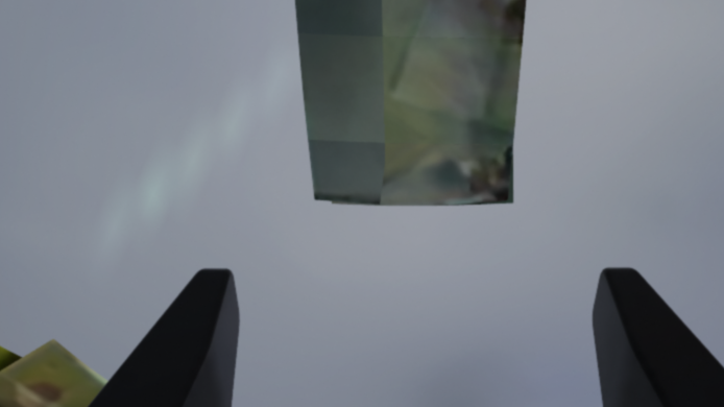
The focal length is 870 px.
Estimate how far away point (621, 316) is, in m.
0.101
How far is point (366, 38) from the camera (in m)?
0.142
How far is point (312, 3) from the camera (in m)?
0.139
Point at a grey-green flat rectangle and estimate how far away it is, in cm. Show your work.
Location: (450, 76)
Opposite edges: (303, 97), (518, 83)
Size in pixels = sqrt((518 - 303)^2 + (97 - 83)^2) = 215 px
Actual size ≈ 3.6 cm
Depth = focal length * actual size / size in pixels = 870 * 3.6 / 215 = 14.6 cm
